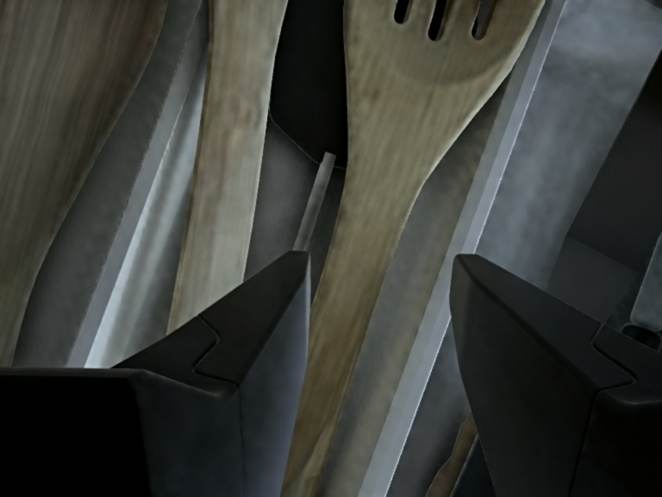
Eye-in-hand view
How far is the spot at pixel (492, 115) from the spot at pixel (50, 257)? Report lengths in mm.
roughly 146 mm
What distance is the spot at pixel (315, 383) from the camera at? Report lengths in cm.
roughly 18.2 cm
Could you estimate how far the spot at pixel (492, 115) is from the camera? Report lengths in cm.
roughly 17.5 cm
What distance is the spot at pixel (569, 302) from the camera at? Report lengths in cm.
roughly 20.0 cm
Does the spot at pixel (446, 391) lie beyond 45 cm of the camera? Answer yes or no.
no
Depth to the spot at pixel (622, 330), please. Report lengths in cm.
roughly 21.5 cm
